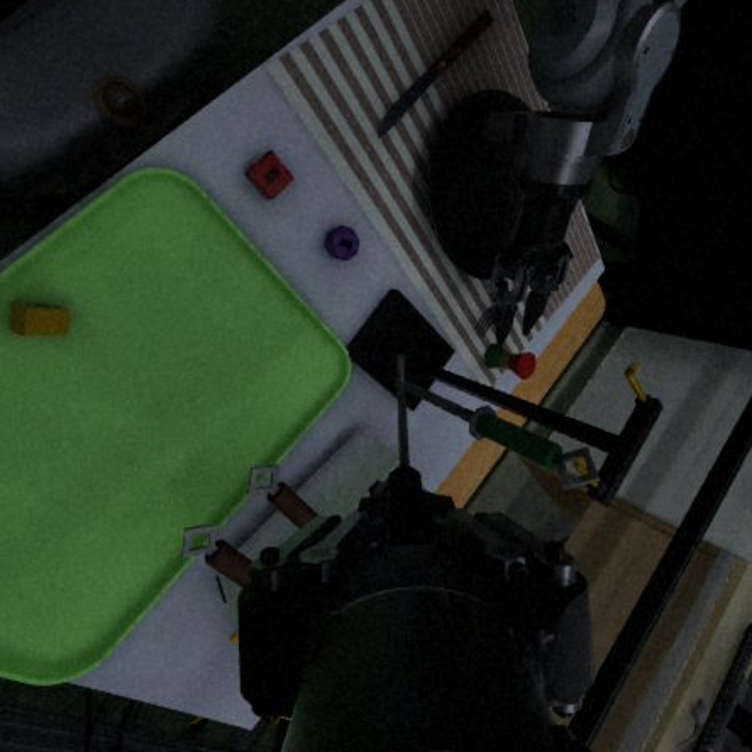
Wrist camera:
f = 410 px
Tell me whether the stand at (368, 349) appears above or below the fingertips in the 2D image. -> above
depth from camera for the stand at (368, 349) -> 44.1 cm
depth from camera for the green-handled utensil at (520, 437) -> 29.9 cm
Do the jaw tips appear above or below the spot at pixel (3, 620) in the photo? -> above
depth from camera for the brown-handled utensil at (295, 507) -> 34.5 cm
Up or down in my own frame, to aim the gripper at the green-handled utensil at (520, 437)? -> up
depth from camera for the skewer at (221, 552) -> 31.8 cm
